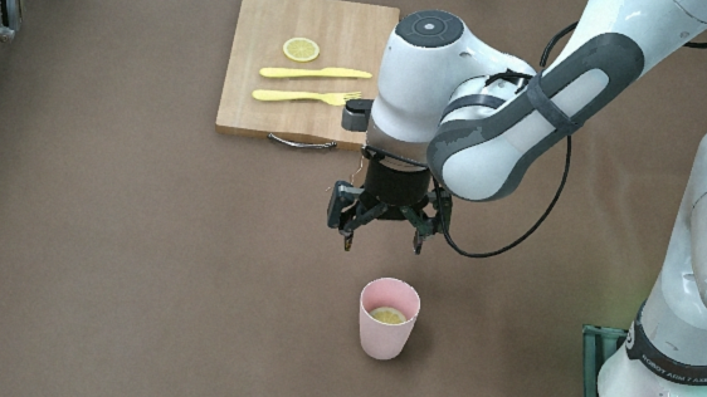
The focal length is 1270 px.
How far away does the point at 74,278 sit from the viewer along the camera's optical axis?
5.382ft

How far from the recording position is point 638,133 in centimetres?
196.0

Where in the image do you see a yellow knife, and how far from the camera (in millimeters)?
(330,70), 1946 millimeters

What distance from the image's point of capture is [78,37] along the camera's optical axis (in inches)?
77.52

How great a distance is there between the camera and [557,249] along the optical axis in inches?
69.76

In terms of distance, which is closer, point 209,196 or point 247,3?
point 209,196

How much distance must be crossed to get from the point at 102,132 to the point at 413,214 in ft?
1.82

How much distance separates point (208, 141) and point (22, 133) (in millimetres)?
265

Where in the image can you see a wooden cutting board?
(323, 21)

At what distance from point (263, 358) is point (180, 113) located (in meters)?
0.46

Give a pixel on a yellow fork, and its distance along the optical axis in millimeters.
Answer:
[282, 96], 1891 millimeters

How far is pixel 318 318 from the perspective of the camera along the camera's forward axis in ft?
5.38

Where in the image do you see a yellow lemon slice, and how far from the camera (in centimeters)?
(306, 54), 196.8 centimeters

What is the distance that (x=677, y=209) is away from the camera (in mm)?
1852

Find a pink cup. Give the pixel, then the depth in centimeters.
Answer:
(398, 293), 159.9 centimeters

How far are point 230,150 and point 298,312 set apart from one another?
0.31 metres

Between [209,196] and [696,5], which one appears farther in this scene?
[209,196]

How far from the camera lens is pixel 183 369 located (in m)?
1.56

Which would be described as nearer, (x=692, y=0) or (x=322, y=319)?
(x=692, y=0)

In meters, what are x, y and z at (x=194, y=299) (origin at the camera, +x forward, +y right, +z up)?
(1.638, -0.206, -0.131)

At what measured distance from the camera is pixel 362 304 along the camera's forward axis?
1586 mm

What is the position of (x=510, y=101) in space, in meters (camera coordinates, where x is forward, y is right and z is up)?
(1.246, 0.154, 0.096)
